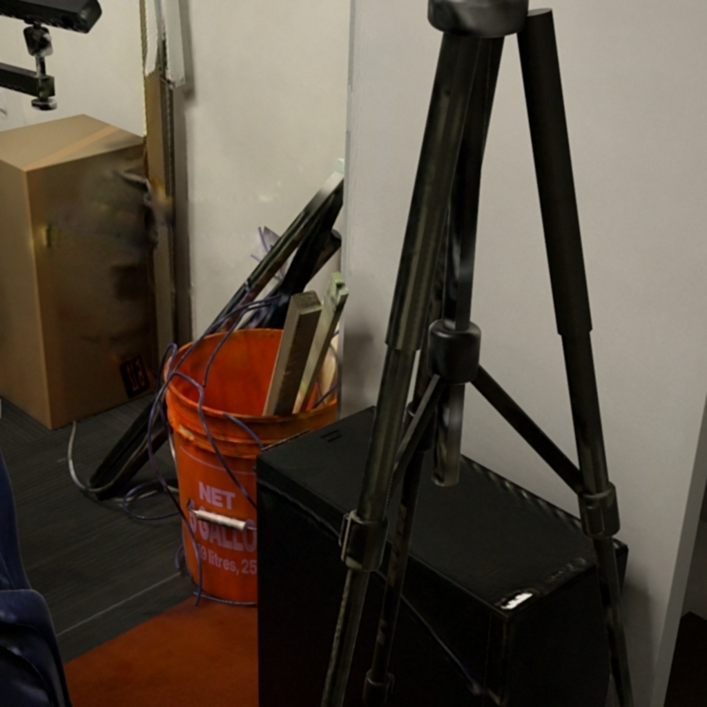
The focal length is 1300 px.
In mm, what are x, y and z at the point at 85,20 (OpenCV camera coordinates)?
(-299, -371, 1452)

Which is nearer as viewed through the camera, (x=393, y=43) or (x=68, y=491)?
(x=393, y=43)

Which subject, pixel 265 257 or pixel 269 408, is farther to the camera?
pixel 265 257

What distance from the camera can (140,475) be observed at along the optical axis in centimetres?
248.2

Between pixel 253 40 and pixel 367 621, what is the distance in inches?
43.35

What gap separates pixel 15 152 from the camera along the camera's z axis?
8.065 feet

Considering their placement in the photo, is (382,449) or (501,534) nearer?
(382,449)

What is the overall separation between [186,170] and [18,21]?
605mm

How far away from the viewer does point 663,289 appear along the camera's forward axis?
1416 millimetres

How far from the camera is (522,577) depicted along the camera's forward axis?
1465mm

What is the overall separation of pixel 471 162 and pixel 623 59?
1.554 feet

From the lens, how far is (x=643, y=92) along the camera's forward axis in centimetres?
136.0

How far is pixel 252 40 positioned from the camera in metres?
2.252

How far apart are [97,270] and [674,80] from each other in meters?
1.488

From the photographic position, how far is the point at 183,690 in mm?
1953

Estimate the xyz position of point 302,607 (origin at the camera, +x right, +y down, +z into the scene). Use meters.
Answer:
(-0.067, 0.333, 1.709)

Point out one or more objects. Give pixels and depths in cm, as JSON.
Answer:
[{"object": "slat", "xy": [302, 326], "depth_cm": 175.1}]

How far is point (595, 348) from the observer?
4.956ft
